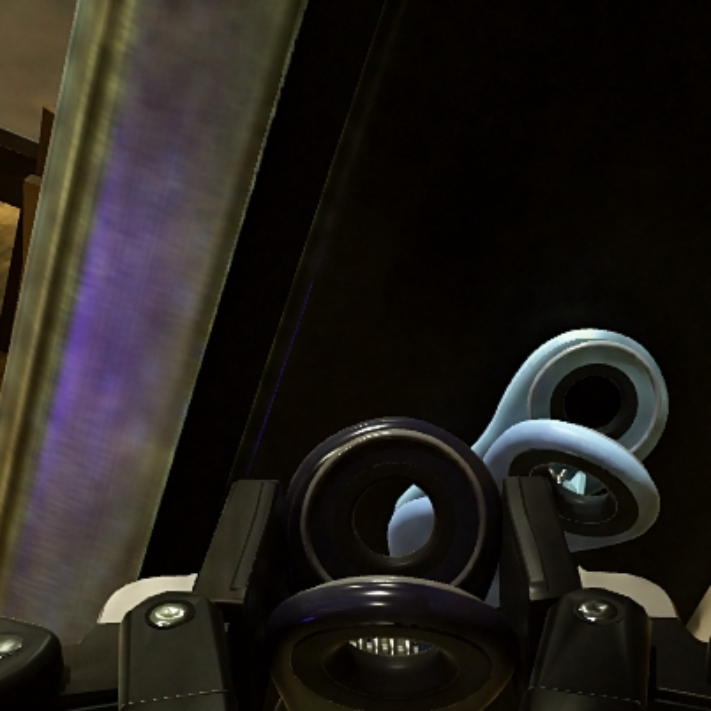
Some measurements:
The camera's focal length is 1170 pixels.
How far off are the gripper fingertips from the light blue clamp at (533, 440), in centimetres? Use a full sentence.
Right now, the light blue clamp at (533, 440) is 4.4 cm from the gripper tips.
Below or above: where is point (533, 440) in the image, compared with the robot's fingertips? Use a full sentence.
Point (533, 440) appears above the robot's fingertips in the image.
